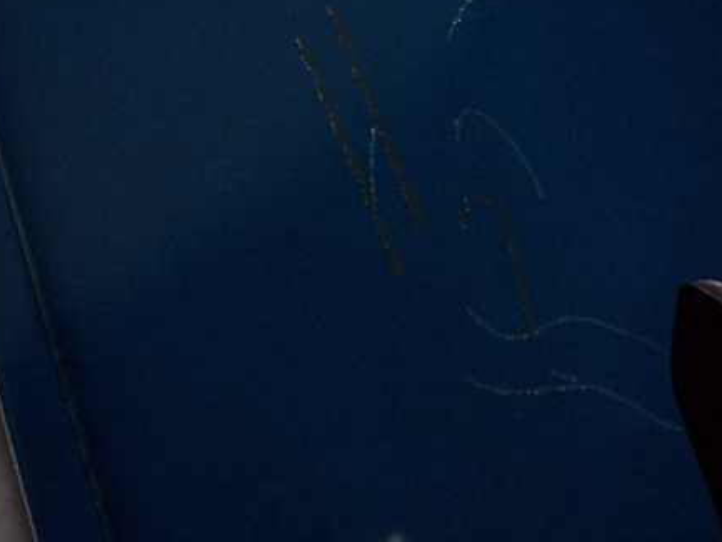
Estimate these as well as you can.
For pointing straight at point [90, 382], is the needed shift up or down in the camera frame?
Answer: down
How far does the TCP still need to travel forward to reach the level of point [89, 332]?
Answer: about 74 mm
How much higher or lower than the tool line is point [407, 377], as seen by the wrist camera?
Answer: down by 44 mm
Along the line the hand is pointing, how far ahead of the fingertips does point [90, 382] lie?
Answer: about 69 mm
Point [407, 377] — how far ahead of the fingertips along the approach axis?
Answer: about 74 mm
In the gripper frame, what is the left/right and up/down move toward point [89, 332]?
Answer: left by 23 mm and down by 36 mm
